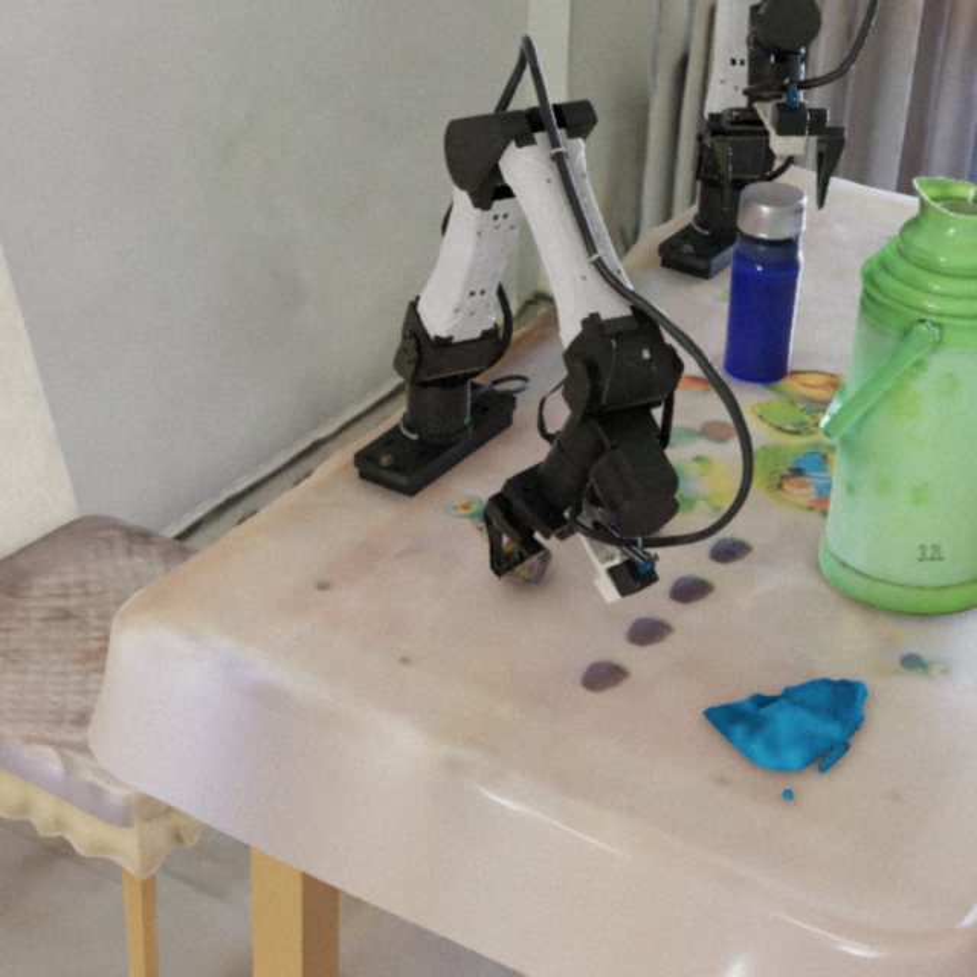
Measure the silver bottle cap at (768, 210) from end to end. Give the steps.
Actual span ~ 6.8 cm
Edge pixels: (738, 210), (805, 210)
Span in the image = 805 - 738 = 67 px
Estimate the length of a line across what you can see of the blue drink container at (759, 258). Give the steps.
Actual span ~ 6.9 cm
Edge pixels: (728, 304), (795, 310)
Span in the image = sqrt((795 - 728)**2 + (310 - 304)**2) = 67 px
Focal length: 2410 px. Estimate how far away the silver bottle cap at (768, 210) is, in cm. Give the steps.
Depth = focal length * actual span / span in the image = 2410 * 6.8 / 67 = 244.6 cm
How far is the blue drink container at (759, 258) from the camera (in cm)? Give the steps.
Depth = focal length * actual span / span in the image = 2410 * 6.9 / 67 = 248.2 cm
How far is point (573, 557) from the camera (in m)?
2.240
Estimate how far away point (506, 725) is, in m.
2.011
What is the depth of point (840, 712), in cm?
202.0
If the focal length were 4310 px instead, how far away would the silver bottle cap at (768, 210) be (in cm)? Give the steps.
Depth = focal length * actual span / span in the image = 4310 * 6.8 / 67 = 437.4 cm
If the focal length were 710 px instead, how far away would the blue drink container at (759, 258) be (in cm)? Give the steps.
Depth = focal length * actual span / span in the image = 710 * 6.9 / 67 = 73.1 cm
